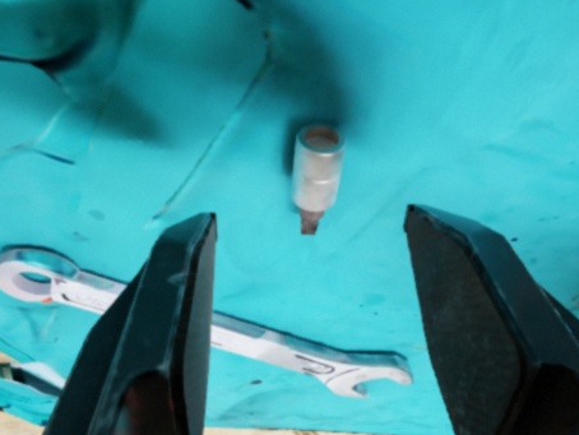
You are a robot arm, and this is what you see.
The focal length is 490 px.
Prompt: Please tell me the depth of pixel 415,86 as seen from the camera. In centimeters, please.
Response: 11.1 centimetres

Prompt: Does the silver open end wrench at 264,346 fall at a range of less than 9.1 centimetres from the camera? (yes/no)
Response: no

Prompt: How far apart, point to point, are pixel 550,272 and the silver open end wrench at 264,346 (centimeters)?
Response: 10.6 centimetres

Prompt: what's the gap in depth from pixel 168,277 to pixel 279,245
In centimeters, please.
Response: 8.5 centimetres

Prompt: Can you tell me whether pixel 26,172 or pixel 550,272 is closer to the camera?
Response: pixel 26,172

Prompt: Check: pixel 319,411 nearer than 35 centimetres to camera? (yes/no)
Response: yes

Prompt: Camera-to-pixel 434,410 range (centimeters)?
Response: 26.8 centimetres

Prompt: I'd like to know the distance between pixel 319,411 and pixel 279,245. In centimeters, please.
Response: 14.6 centimetres

